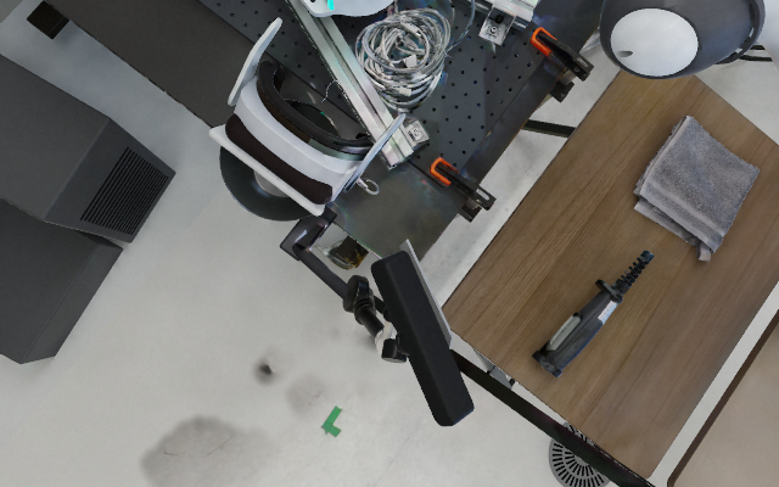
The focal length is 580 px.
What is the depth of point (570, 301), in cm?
97.2
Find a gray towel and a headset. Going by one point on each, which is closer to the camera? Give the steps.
Gray towel: at (672, 191), depth ≈ 98.9 cm
Headset: at (308, 172), depth ≈ 75.2 cm
Comparison: 75.2 < 98.9
Answer: headset
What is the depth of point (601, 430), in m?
0.96
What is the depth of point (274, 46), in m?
0.87
